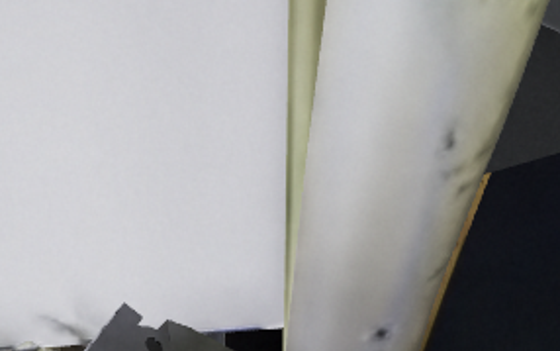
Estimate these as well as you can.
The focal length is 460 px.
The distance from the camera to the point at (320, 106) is 67 millimetres.
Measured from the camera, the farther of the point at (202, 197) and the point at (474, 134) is the point at (202, 197).
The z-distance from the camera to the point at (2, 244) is 177 millimetres.
